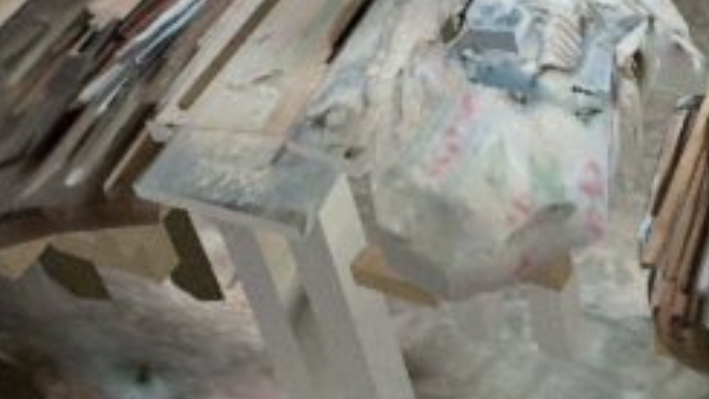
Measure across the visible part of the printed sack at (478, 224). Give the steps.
Real span ≈ 24.0 cm
Edge pixels: (451, 303), (524, 96)
Span in pixels = √((524 − 451)² + (303 − 96)²) = 219 px
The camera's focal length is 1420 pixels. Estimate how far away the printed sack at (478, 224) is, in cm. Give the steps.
Depth = focal length × real span / span in pixels = 1420 × 24.0 / 219 = 155.6 cm
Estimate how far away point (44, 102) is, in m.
1.884
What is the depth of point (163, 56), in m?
1.838
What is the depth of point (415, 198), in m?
1.474
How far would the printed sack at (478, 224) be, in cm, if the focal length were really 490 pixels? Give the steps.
Depth = focal length × real span / span in pixels = 490 × 24.0 / 219 = 53.7 cm
